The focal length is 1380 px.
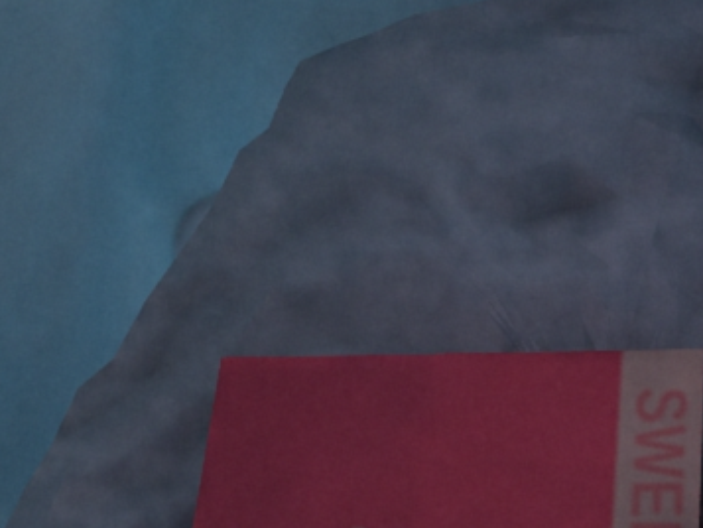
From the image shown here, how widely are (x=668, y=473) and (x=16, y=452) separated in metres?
0.132

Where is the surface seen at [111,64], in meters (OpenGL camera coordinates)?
(-0.043, 0.036, -0.252)

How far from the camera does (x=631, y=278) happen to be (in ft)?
0.707

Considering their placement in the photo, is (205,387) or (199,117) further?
(199,117)

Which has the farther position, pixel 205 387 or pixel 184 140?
pixel 184 140

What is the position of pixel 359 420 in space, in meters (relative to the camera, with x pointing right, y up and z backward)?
(0.001, -0.020, -0.175)

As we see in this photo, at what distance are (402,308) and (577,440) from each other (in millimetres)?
57

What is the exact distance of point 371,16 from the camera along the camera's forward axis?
0.317m

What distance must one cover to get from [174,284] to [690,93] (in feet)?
0.315

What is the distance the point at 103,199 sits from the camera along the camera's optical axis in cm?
28.1

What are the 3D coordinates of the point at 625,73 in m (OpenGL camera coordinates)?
(0.048, 0.034, -0.244)

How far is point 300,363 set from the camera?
0.591 feet

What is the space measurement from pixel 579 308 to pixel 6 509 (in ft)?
0.369

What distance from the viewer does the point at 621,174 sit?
23.2 cm

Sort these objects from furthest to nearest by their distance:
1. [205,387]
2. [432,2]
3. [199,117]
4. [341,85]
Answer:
[199,117]
[432,2]
[341,85]
[205,387]

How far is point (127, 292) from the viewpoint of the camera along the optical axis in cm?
30.7

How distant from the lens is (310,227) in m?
0.234

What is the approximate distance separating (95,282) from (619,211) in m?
0.111

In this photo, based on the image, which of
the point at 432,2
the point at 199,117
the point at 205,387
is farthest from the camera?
the point at 199,117

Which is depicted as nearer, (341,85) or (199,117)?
(341,85)

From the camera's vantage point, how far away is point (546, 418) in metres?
0.170

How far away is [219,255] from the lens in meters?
0.231

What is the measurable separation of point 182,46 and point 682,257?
0.138m
